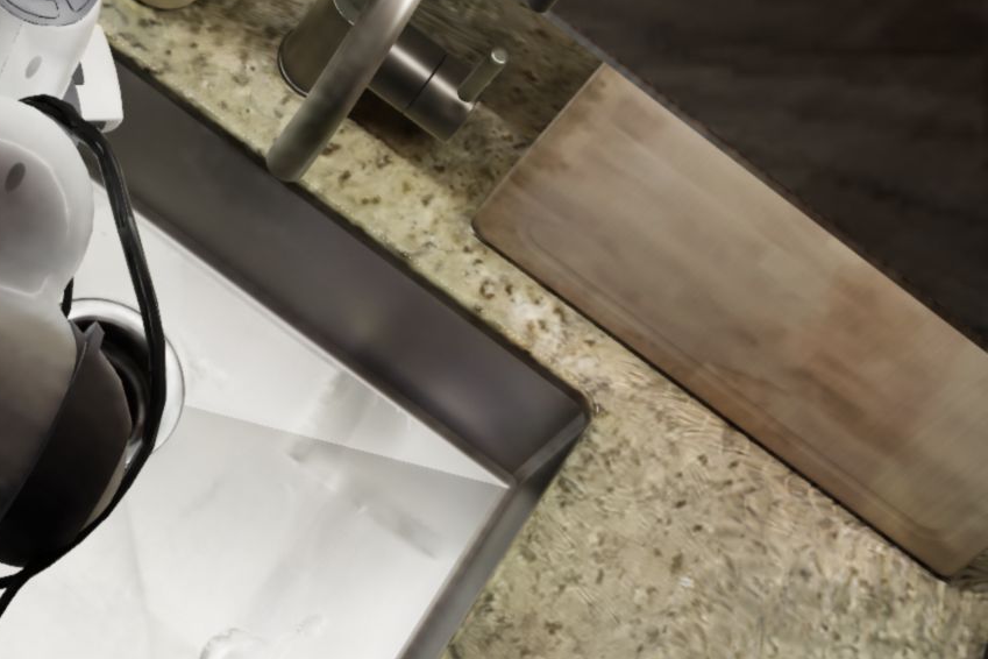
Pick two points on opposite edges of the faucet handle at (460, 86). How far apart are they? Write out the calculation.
Actual size ~ 3.2 cm
Edges: (436, 68), (478, 100)
Apparent size = sqrt((478 - 436)**2 + (100 - 68)**2) = 53 px
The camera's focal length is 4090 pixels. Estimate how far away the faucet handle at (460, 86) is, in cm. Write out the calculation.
Depth = focal length * actual size / apparent size = 4090 * 3.2 / 53 = 246.9 cm
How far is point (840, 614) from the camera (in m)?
2.549
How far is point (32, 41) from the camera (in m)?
2.226
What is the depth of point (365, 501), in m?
2.646
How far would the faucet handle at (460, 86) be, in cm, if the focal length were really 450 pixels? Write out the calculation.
Depth = focal length * actual size / apparent size = 450 * 3.2 / 53 = 27.2 cm
